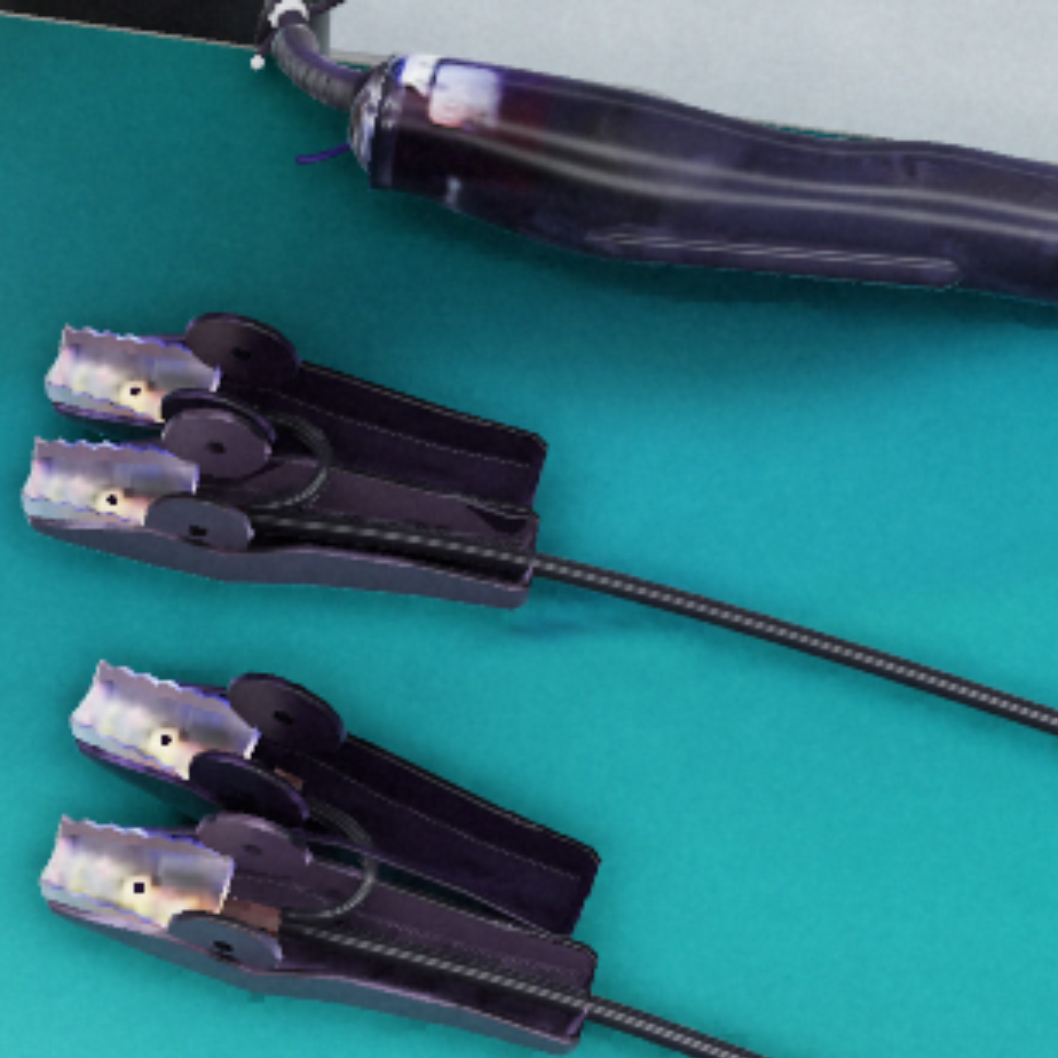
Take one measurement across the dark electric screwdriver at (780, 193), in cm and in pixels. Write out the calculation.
True size: about 3.4 cm
Endpoints: (766, 274), (792, 130)
Size in the image = sqrt((792 - 766)^2 + (274 - 130)^2) = 146 px
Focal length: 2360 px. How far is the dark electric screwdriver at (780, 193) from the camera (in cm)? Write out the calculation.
Depth = focal length * true size / size in the image = 2360 * 3.4 / 146 = 55.0 cm
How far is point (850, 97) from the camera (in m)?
1.538
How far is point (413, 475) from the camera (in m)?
0.553
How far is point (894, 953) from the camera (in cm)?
50.2
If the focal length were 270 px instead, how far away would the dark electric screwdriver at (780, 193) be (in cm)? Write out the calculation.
Depth = focal length * true size / size in the image = 270 * 3.4 / 146 = 6.3 cm
